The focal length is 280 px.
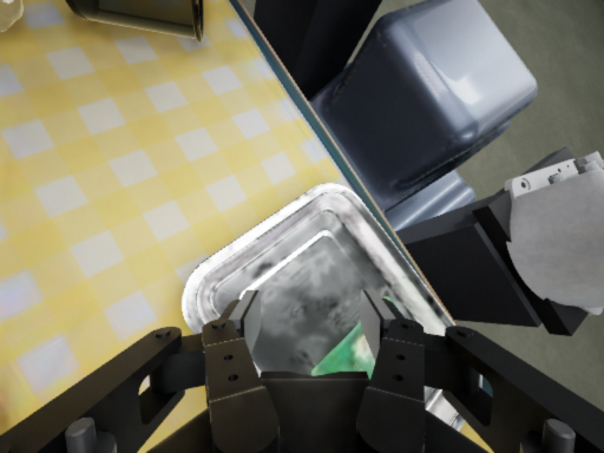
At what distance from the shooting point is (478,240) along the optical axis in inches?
13.32

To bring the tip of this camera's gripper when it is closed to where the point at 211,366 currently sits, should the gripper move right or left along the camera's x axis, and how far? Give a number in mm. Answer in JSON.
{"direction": "left", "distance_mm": 28}

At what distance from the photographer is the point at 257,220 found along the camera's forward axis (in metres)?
0.25

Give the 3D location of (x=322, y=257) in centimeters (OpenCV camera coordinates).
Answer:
(2.0, 3.0, 26.1)

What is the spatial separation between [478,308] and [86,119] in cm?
50.0

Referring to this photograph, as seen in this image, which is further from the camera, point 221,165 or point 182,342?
point 221,165

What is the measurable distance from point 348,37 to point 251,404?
0.57 meters

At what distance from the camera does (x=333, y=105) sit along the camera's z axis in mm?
479

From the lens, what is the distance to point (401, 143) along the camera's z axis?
405 mm

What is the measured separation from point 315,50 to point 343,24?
0.06 metres

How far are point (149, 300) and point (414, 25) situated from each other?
0.42 meters

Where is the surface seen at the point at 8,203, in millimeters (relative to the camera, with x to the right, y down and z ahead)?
(-214, -17, 202)

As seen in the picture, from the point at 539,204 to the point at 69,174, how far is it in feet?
1.49

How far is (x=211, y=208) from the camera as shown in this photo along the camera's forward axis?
0.24 m

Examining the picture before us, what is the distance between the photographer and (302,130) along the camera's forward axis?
0.29m

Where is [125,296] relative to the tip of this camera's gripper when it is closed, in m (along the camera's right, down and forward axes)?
(-0.138, 0.009, 0.062)

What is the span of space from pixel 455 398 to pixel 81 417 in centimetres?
10.8

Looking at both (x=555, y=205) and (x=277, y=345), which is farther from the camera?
(x=555, y=205)

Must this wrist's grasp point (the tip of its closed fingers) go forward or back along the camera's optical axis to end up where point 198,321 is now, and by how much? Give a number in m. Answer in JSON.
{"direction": "forward", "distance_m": 0.054}

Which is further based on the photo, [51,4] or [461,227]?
[461,227]

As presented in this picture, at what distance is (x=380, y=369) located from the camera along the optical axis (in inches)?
2.78

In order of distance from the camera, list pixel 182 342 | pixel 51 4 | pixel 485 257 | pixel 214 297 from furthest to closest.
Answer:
pixel 485 257 → pixel 51 4 → pixel 214 297 → pixel 182 342

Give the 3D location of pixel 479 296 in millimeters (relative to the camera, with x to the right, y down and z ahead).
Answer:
(242, 96, 376)

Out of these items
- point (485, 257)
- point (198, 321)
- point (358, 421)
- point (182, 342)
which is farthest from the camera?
point (485, 257)

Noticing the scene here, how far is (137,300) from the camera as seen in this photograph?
211 mm

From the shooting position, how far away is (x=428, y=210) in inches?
30.18

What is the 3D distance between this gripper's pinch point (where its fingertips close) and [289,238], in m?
0.12
